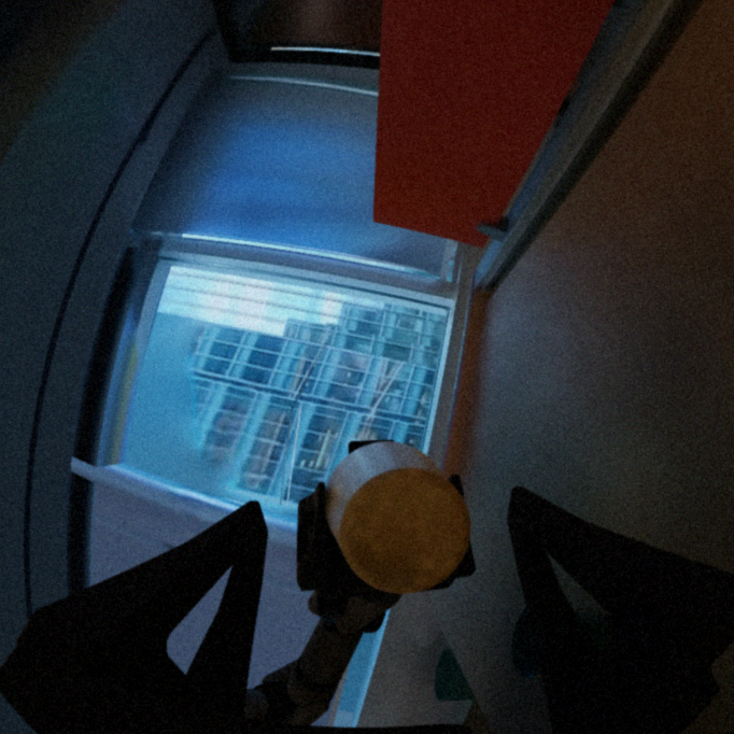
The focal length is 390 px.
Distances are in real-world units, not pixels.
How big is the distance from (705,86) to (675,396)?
335 mm

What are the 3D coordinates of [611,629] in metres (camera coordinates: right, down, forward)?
(0.236, 0.252, 0.263)

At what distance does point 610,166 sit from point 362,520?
0.591 metres

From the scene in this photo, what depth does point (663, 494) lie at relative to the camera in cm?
26.5

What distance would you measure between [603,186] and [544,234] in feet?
0.805

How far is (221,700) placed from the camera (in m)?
0.068

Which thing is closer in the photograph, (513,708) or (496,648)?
(513,708)

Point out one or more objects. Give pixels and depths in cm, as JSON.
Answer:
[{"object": "yellow plastic cup", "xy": [392, 503], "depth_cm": 14.8}]

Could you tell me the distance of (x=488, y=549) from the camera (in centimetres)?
66.1

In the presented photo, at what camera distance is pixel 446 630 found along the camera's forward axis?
2.419 ft

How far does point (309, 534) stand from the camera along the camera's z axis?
251 millimetres

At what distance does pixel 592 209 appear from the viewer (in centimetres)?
50.3

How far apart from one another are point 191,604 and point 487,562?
0.714m

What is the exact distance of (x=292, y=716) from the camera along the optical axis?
1.272 feet

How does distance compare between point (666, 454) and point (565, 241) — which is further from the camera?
point (565, 241)

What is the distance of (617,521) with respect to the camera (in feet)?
1.056

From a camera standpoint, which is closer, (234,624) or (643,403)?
(234,624)

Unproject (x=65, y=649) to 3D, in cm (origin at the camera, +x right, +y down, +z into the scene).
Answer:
(-4.5, 4.1, 3.4)
